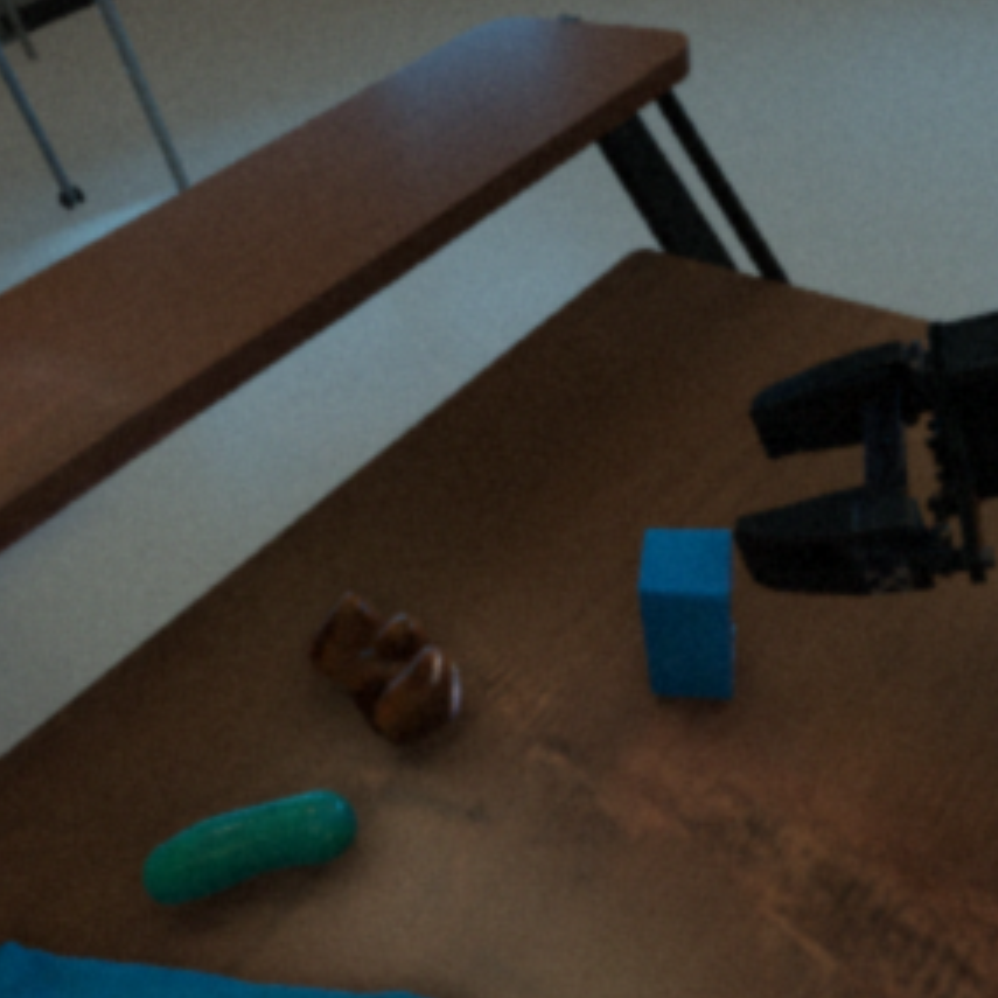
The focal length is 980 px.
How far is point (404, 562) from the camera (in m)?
0.450
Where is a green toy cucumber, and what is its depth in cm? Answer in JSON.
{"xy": [313, 831], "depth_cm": 33.2}
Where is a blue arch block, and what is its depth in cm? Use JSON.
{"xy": [681, 632], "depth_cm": 34.1}
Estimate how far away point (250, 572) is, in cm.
46.4
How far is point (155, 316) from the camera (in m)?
0.389
